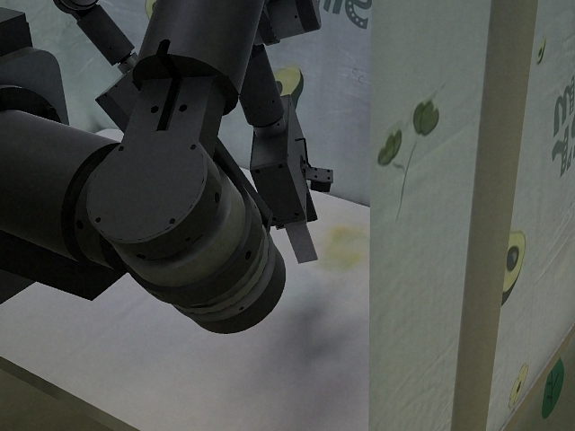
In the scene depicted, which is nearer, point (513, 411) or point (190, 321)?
point (513, 411)

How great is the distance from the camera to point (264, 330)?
1.174 meters

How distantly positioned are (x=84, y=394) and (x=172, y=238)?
1.995 ft

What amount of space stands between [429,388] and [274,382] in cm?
35.5

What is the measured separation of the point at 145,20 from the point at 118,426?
0.798 m

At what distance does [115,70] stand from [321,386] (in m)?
0.834

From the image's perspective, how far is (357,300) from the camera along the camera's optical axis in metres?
1.228

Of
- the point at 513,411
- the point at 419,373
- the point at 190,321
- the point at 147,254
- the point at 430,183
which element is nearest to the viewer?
the point at 147,254

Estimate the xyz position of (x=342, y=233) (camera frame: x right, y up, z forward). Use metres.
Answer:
(0.087, -0.029, 1.378)

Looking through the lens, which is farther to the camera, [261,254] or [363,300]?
[363,300]

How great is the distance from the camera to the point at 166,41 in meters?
0.574

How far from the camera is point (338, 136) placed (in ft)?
4.671

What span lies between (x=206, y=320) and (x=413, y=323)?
174mm

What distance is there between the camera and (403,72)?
568mm

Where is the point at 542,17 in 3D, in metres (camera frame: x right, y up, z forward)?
(0.217, 0.169, 0.751)

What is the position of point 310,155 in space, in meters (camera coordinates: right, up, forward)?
(0.038, 0.100, 1.477)

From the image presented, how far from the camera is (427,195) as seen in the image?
650mm

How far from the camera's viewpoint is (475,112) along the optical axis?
684 mm

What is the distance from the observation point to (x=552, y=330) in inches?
42.73

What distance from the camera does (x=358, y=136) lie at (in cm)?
140.0

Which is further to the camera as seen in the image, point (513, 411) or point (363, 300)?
point (363, 300)

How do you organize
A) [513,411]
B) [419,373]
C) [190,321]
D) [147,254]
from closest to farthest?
1. [147,254]
2. [419,373]
3. [513,411]
4. [190,321]

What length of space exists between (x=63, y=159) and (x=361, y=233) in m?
0.813
